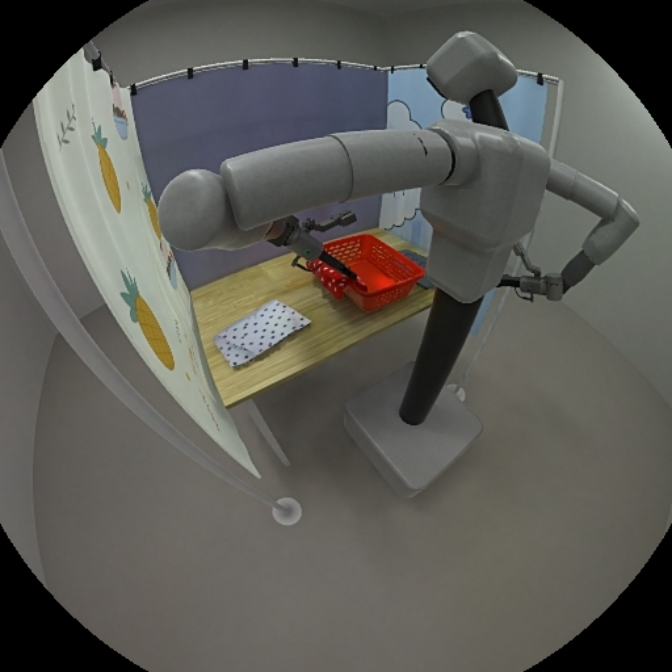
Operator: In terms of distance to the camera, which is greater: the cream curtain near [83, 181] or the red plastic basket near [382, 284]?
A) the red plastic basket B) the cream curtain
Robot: A
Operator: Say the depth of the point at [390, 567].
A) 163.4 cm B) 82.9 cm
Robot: B
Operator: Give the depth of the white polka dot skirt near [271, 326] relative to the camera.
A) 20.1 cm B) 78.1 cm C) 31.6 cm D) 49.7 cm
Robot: B
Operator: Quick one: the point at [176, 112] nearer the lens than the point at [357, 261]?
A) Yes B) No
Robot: A
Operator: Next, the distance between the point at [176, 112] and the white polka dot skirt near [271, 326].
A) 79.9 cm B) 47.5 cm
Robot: A
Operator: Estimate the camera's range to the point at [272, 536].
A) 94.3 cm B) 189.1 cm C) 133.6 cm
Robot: A
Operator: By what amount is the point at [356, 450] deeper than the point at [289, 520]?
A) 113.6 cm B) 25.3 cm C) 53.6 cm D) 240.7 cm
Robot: B
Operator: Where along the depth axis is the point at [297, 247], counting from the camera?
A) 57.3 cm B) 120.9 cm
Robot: A
